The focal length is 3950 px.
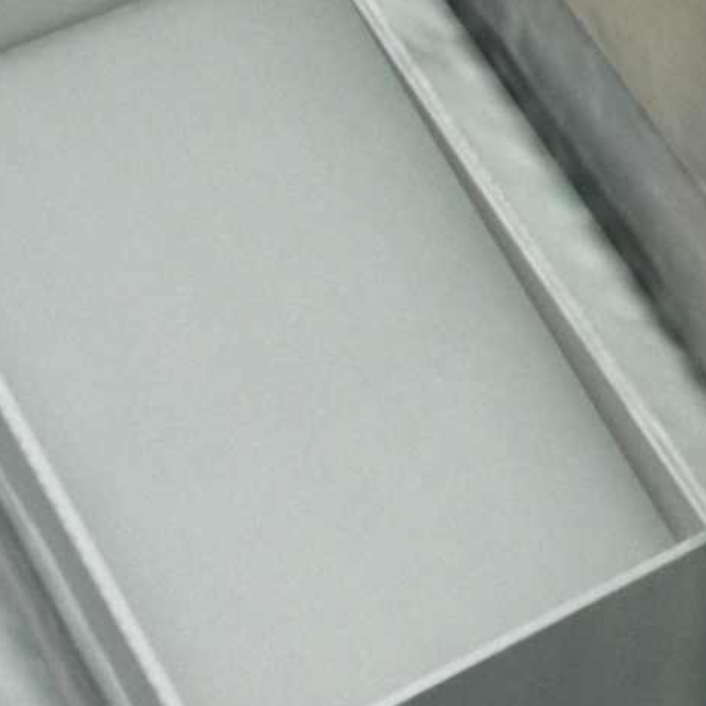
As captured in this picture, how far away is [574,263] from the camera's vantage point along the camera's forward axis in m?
0.599

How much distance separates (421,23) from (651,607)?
0.105 metres

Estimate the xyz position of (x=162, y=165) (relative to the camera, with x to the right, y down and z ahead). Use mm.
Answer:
(-34, -33, 698)

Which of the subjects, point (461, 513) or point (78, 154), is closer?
point (461, 513)

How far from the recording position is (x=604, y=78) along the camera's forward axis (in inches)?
22.72

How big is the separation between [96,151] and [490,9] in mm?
112

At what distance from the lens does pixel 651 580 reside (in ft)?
1.888

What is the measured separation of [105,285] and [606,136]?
12.7 cm

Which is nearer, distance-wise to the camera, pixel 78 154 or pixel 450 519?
pixel 450 519

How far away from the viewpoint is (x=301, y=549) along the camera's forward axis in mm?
651

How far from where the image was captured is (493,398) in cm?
66.9

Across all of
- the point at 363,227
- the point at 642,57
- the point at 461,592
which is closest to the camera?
the point at 642,57

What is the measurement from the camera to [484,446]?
66.3 centimetres

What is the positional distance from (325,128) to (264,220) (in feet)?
0.076

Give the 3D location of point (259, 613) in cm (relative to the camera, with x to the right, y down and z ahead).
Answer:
(-1.5, 4.2, 64.4)

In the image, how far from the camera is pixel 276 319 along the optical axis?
678 mm

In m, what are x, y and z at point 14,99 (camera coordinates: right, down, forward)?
(-0.061, -0.045, 0.707)

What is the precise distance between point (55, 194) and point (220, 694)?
106mm

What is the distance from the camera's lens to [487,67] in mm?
622

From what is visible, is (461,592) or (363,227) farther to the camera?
(363,227)

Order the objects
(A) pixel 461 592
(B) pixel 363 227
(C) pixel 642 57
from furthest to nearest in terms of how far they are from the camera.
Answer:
(B) pixel 363 227 → (A) pixel 461 592 → (C) pixel 642 57

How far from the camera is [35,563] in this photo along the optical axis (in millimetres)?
610

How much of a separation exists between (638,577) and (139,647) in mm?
73
